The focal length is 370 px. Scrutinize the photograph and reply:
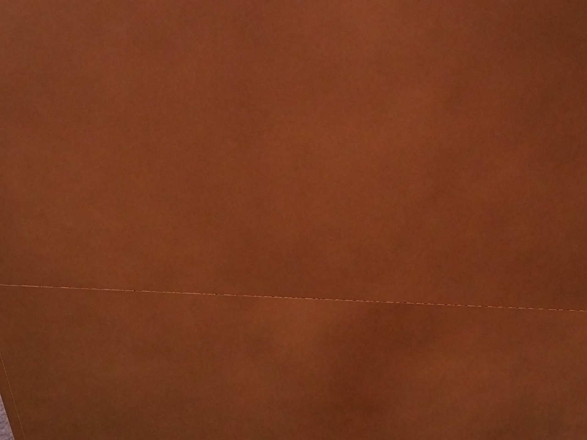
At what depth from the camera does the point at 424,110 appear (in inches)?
8.08

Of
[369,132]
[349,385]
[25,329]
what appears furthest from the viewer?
[349,385]

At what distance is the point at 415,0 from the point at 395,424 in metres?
0.344

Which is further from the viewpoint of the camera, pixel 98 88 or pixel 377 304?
pixel 377 304

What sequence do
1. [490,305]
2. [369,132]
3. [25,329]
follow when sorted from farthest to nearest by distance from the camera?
[490,305], [25,329], [369,132]

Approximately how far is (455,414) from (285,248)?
10.02 inches

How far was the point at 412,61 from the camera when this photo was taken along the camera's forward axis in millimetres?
192

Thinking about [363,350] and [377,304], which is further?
[363,350]

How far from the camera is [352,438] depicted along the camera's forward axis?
0.348 m

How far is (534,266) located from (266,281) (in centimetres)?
19.7

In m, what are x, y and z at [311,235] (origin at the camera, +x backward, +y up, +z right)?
(-0.235, -0.010, 0.012)

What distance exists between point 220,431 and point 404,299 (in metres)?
0.198

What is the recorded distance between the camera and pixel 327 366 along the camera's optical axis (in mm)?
296

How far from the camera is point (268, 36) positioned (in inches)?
7.04

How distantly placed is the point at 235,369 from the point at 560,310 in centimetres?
26.5

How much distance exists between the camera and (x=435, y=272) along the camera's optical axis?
263mm

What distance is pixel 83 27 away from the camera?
16.8 centimetres

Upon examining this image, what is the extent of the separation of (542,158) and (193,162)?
0.696ft

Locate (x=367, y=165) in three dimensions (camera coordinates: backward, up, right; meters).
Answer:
(-0.217, 0.032, 0.044)

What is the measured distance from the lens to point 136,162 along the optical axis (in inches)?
7.89

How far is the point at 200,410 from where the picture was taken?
303 millimetres

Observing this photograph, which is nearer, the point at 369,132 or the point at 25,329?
the point at 369,132

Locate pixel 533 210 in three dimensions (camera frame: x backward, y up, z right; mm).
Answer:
(-247, 6, 161)
